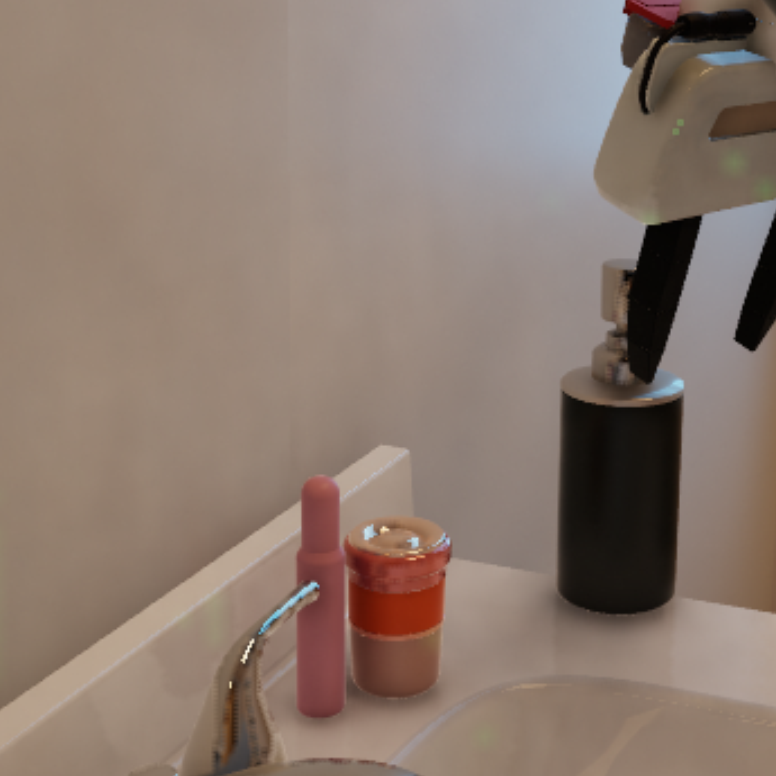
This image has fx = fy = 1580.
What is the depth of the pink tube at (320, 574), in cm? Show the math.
True size ~ 11.1 cm
Edges: (320, 474), (320, 716)
Size in the image = 716 - 474 = 242 px
Depth = focal length * true size / size in the image = 1580 * 11.1 / 242 = 72.5 cm
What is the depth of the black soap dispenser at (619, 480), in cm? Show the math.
True size ~ 12.1 cm
Edges: (615, 613), (622, 385)
Size in the image = sqrt((622 - 615)**2 + (613 - 385)**2) = 228 px
Depth = focal length * true size / size in the image = 1580 * 12.1 / 228 = 83.9 cm
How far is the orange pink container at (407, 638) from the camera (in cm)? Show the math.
True size ~ 4.2 cm
Edges: (351, 638), (442, 638)
Size in the image = 442 - 351 = 91 px
Depth = focal length * true size / size in the image = 1580 * 4.2 / 91 = 72.9 cm
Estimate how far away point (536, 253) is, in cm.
113.4
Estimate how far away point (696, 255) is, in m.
1.577
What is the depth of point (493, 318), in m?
1.065
